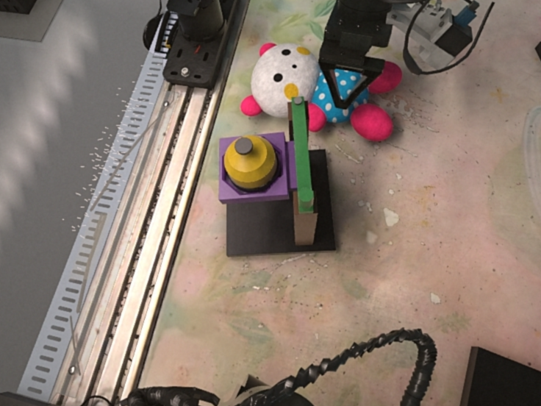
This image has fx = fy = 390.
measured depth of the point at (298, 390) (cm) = 43.1
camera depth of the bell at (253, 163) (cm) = 34.7
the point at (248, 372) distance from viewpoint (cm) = 43.9
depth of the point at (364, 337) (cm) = 44.2
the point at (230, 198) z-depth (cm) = 37.2
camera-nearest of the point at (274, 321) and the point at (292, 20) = point at (274, 321)
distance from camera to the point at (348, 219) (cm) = 48.3
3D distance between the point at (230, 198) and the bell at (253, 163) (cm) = 4.6
